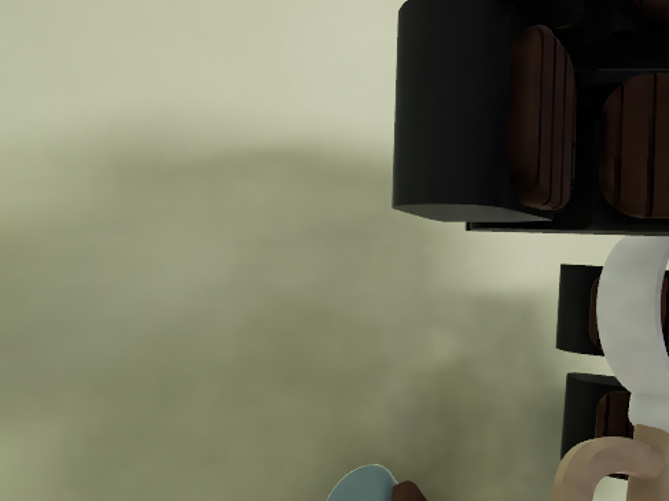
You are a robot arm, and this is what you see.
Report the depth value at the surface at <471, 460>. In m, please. From where the picture was taken, the surface at <471, 460> is about 0.129 metres away.
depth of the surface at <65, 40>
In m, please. The distance from the camera to the surface at <65, 40> is 0.146 metres.
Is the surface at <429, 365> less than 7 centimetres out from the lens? no
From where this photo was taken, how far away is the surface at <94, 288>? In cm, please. The depth of the surface at <94, 288> is 12.1 centimetres.
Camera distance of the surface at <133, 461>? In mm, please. The distance between the lens and the surface at <133, 461> is 109 millimetres.
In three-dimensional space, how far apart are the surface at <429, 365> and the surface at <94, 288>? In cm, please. In the real scene, the surface at <429, 365> and the surface at <94, 288> are separated by 8.7 centimetres, point to point.
